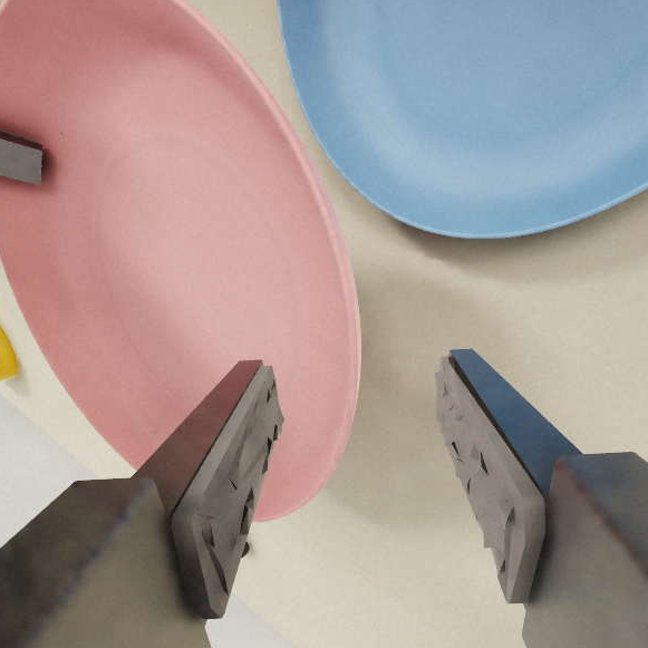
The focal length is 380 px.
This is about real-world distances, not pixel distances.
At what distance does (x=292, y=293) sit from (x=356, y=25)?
13.9cm

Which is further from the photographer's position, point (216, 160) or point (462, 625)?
point (462, 625)

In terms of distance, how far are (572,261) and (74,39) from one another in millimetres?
204

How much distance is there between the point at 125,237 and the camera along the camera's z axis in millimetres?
183

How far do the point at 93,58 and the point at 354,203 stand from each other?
0.398 ft

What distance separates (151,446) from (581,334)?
0.23m

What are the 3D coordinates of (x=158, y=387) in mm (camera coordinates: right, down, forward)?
(-84, 38, 208)

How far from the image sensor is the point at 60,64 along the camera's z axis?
0.514ft

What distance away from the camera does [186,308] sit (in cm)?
17.4

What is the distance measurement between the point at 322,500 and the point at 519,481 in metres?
0.31

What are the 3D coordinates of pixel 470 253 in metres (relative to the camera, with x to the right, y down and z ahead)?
(0.078, -0.032, 0.191)

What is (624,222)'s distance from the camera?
15.1 cm

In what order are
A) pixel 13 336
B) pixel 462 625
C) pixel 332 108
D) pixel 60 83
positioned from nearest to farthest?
pixel 60 83, pixel 332 108, pixel 462 625, pixel 13 336

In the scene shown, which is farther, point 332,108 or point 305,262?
point 332,108

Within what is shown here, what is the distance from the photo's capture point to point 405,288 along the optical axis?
216mm

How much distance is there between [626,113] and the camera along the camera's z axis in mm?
141

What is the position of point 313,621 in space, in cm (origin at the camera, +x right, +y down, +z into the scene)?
(-0.7, 33.1, 37.1)

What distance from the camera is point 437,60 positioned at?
177mm

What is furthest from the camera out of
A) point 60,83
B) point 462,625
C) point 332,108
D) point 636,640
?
point 462,625

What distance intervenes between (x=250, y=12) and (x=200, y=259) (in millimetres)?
156

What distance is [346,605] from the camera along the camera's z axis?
0.33m

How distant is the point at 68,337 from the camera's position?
21.7cm

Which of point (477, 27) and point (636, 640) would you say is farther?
point (477, 27)
